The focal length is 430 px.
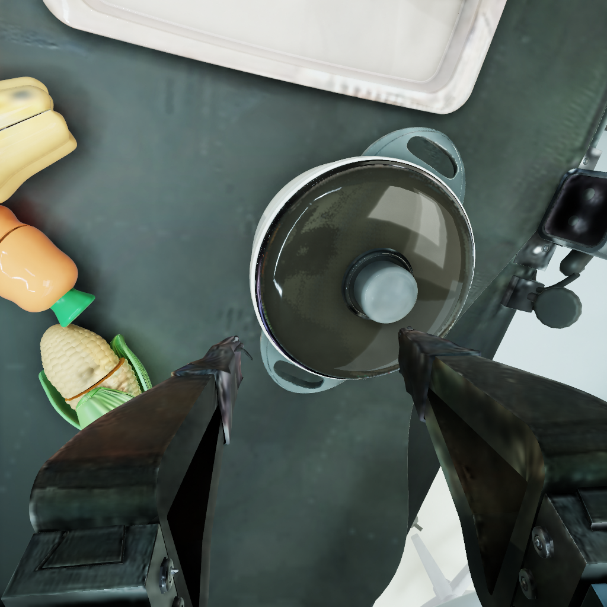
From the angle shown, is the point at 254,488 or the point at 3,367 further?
the point at 254,488

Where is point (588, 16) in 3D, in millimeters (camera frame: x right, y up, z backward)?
(164, 164, -249)

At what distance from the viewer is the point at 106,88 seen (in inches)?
8.44

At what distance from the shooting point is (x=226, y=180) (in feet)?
0.792

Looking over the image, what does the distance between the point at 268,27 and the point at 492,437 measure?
0.217m

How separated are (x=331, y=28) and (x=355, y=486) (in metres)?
0.312

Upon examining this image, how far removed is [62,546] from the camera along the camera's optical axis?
66 millimetres

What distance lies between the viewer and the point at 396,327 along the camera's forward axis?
216 millimetres

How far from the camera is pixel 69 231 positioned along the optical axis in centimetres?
23.5

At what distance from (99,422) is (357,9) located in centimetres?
23.1

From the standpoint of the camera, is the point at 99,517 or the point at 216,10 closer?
the point at 99,517

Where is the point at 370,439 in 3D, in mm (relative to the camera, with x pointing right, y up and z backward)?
(51, -103, -330)

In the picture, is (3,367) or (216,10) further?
(3,367)

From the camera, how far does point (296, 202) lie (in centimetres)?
19.0

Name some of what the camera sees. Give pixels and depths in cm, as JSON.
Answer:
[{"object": "toy carrot", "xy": [26, 284], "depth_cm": 20.5}, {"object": "white pot", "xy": [382, 148], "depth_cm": 20.4}, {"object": "dark pot lid", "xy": [353, 293], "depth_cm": 20.2}]

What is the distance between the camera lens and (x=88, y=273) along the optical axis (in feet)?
0.802

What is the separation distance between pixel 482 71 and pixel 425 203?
0.365 feet

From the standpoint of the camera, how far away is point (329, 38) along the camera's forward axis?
0.224 metres
